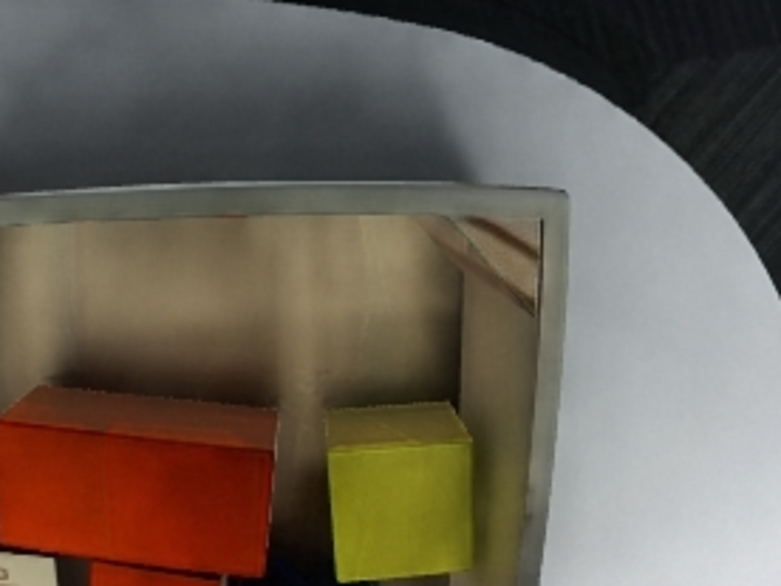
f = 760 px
How wide do my fingers need to spread to hold the small yellow block at (411, 448)? Answer in a sentence. -> The real width of the small yellow block at (411, 448) is roughly 2.9 centimetres.
Tell me how far into the scene the small yellow block at (411, 448) sits, measured from the camera. Answer in a sentence. -> The photo places the small yellow block at (411, 448) at a depth of 14.5 centimetres.
